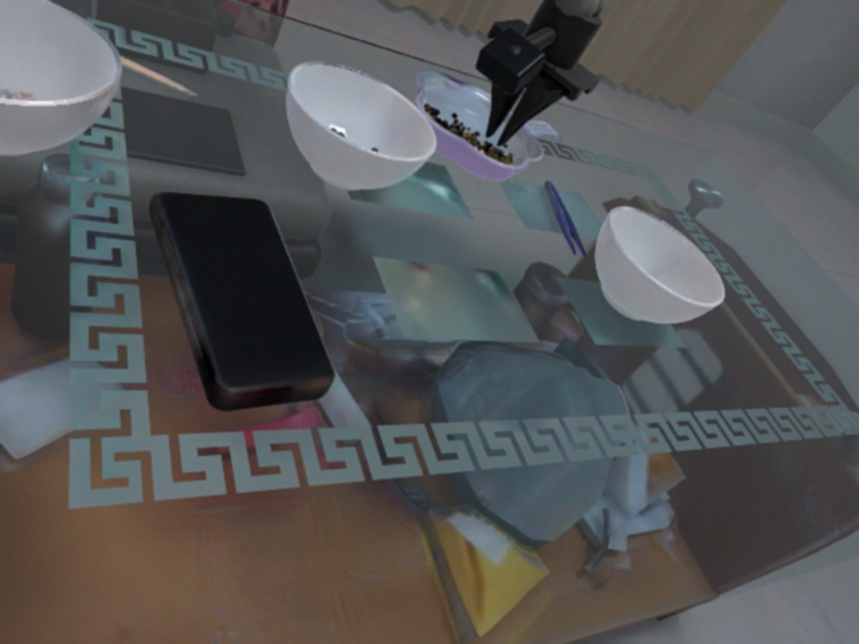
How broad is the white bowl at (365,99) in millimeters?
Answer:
117 millimeters
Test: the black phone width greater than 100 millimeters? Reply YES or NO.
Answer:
NO
